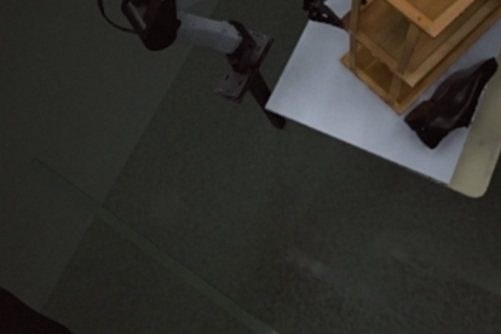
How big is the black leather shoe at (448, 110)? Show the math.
Physical span ~ 27.0 cm
Opposite edges: (419, 139), (498, 63)
Apparent span = sqrt((498 - 419)**2 + (139 - 63)**2) = 110 px
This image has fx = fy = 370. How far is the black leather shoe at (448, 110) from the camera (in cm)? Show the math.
Distance from the camera = focal length * physical span / apparent span = 370 * 27.0 / 110 = 90.8 cm
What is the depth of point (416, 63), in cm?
79.4
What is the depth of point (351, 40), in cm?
86.4
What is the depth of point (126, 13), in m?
0.674
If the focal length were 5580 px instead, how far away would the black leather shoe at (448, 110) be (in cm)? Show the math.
Distance from the camera = focal length * physical span / apparent span = 5580 * 27.0 / 110 = 1369.6 cm
